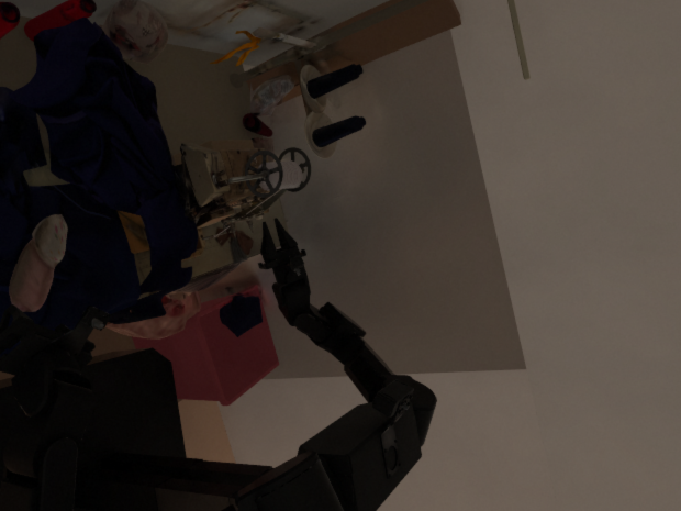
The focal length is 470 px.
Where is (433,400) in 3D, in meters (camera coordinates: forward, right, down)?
(1.007, 0.197, 0.307)

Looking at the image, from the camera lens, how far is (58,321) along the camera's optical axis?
32.25 inches

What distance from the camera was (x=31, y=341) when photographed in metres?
0.638

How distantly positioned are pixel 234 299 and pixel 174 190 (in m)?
0.714

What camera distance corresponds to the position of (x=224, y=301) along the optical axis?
161.5 centimetres

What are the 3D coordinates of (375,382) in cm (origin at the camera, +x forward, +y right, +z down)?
(109.4, 7.9, 29.3)

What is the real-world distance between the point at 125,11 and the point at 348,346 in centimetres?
93.7

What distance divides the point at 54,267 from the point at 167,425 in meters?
0.894

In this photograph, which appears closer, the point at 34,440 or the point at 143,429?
the point at 34,440

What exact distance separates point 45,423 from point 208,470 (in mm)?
611

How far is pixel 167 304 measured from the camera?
1.430 meters

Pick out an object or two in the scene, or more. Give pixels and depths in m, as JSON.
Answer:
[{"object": "clear bag", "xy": [269, 90], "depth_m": 1.269}, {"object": "navy blue fabric", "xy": [99, 113], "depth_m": 0.853}, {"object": "overlock machine", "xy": [210, 179], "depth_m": 0.920}, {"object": "plastic bag", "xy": [133, 35], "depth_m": 0.960}, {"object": "navy thread cone", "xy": [339, 129], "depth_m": 1.171}]

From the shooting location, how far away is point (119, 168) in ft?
2.875

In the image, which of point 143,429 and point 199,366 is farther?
point 199,366

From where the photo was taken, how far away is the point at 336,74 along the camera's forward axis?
116.1 centimetres

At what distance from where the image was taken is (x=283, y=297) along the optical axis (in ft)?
3.593

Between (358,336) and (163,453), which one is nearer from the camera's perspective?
(358,336)

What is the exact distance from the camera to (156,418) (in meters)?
1.490
